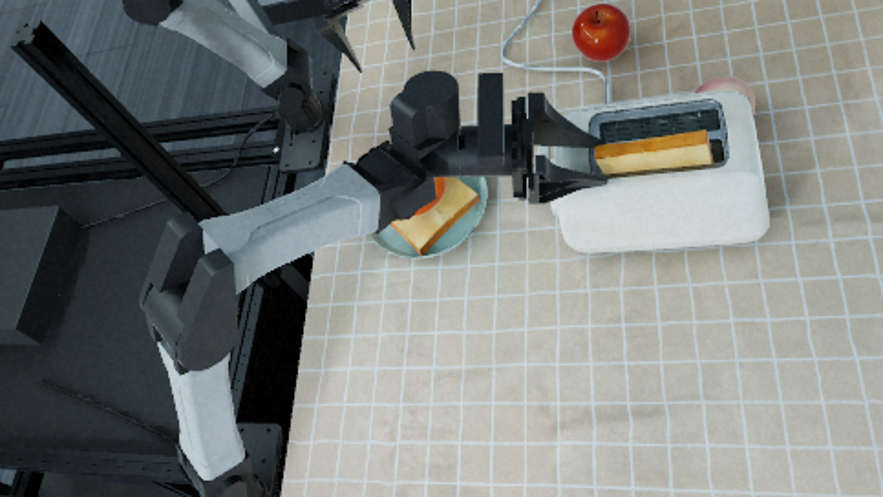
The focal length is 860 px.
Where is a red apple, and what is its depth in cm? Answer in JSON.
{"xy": [602, 30], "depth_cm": 119.6}
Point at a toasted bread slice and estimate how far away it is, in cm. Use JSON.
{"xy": [611, 159], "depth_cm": 93.5}
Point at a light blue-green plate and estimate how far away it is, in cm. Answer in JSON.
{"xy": [392, 236], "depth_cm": 122.7}
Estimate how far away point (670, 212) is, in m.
0.968
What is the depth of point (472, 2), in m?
1.415
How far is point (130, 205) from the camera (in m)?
1.530
